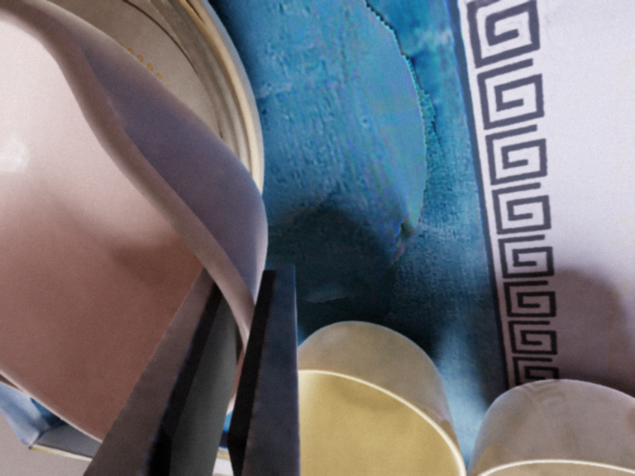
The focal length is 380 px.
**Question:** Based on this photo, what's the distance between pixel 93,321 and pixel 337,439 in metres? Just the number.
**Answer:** 0.168

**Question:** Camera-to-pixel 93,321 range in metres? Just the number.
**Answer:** 0.175

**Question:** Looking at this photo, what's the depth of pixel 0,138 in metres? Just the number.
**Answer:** 0.156

